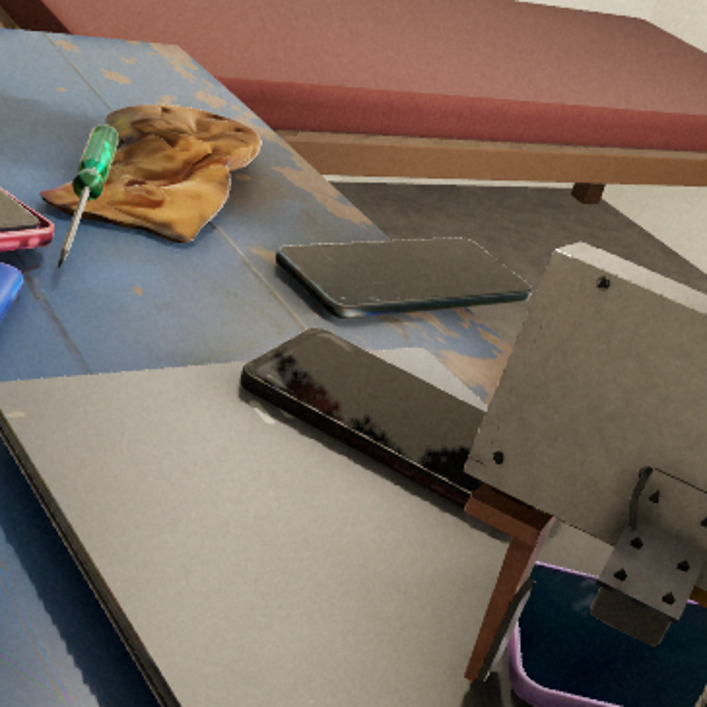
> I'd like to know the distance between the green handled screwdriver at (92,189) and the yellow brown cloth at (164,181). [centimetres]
6.3 cm
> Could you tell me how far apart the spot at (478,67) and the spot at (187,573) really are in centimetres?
194.9 cm
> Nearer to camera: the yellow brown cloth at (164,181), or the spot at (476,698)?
the spot at (476,698)
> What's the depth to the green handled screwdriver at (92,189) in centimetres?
74.7 cm
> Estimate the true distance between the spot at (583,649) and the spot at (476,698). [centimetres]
5.3 cm
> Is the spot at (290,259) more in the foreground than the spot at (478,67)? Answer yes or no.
yes
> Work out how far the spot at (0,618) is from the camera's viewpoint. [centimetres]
44.2 cm
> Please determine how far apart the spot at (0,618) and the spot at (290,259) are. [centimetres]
35.5 cm
